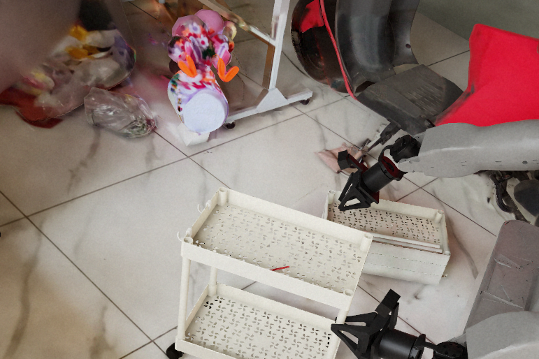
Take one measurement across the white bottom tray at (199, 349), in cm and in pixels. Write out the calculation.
True size ~ 31.9 cm
Edges: (179, 309), (337, 349)
Apparent size = sqrt((337 - 179)**2 + (349 - 309)**2) = 163 px
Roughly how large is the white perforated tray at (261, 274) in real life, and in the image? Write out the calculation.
True size ~ 32.9 cm
Edges: (197, 219), (361, 273)
Apparent size = sqrt((361 - 197)**2 + (273 - 219)**2) = 173 px
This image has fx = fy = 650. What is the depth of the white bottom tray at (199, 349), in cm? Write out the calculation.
Depth = focal length * true size / apparent size = 650 * 31.9 / 163 = 127.2 cm
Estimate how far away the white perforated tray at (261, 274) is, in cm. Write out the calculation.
Depth = focal length * true size / apparent size = 650 * 32.9 / 173 = 123.6 cm
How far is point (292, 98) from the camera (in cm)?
223.7
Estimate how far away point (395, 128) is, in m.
2.038
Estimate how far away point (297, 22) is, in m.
2.264
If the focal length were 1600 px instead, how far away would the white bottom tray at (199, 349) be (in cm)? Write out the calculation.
Depth = focal length * true size / apparent size = 1600 * 31.9 / 163 = 313.1 cm
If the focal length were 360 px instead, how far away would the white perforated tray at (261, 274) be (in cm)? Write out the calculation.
Depth = focal length * true size / apparent size = 360 * 32.9 / 173 = 68.5 cm
